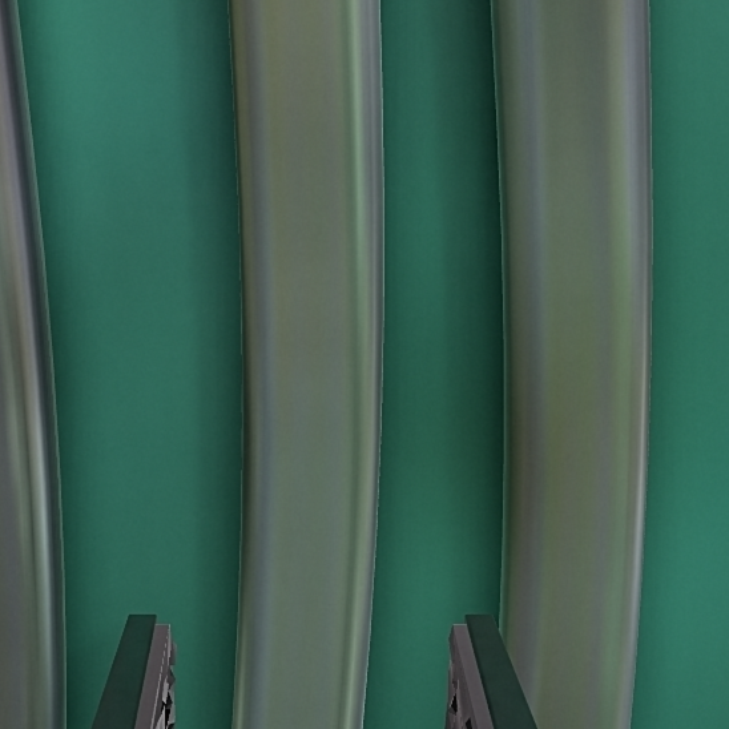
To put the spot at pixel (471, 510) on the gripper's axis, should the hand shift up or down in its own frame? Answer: down
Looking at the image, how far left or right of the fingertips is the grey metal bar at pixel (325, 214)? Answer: right 0.004m
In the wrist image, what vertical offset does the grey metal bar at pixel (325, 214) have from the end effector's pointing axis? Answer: up 0.056m
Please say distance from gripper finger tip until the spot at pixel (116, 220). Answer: approximately 0.103m
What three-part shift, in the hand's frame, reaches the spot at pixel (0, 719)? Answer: left 0.064m, down 0.053m, forward 0.064m
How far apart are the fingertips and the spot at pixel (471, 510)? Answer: approximately 0.088m
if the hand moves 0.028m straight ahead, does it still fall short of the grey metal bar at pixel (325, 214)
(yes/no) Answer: yes
